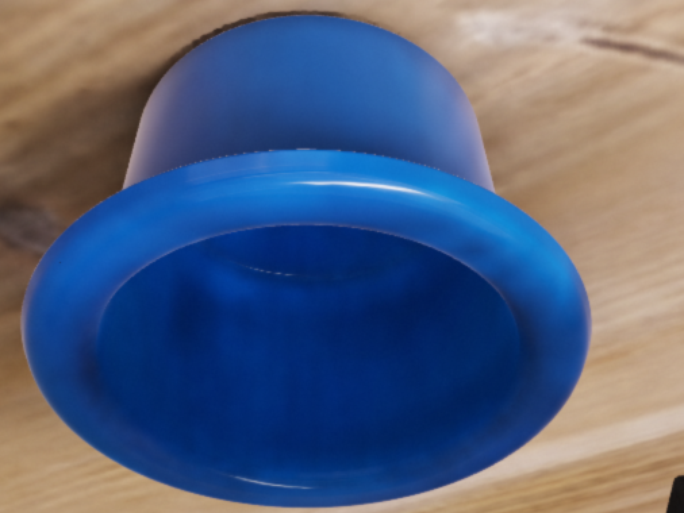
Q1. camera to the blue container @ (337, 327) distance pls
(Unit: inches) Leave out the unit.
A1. 6.4

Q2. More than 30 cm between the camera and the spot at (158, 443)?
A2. no

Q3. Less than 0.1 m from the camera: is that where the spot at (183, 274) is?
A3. no

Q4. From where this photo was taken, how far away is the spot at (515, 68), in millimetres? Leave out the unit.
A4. 143

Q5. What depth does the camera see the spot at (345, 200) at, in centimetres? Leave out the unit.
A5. 9.6

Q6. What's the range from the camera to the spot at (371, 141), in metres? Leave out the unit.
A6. 0.111

